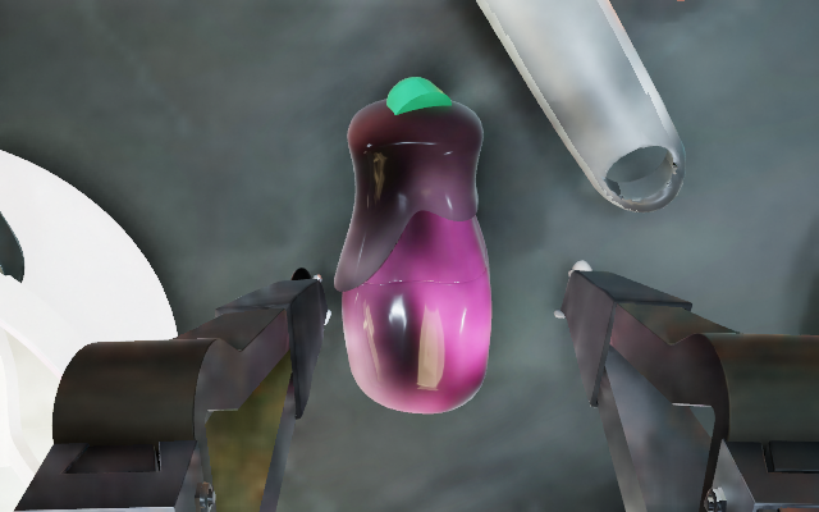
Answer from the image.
how should the end effector move to reach point (227, 144), relative to itself
49 millimetres to the left, then 30 millimetres up, then 19 millimetres forward

side-to-side offset of point (511, 92) from fingertips
15 millimetres to the right

What planar move lines the claw up with point (492, 124), no forward motion?
11 millimetres to the right, then 35 millimetres up

Quick one: depth of point (511, 92)?
187 millimetres

how far ahead of the gripper tips is point (492, 124) along its axis
15 millimetres

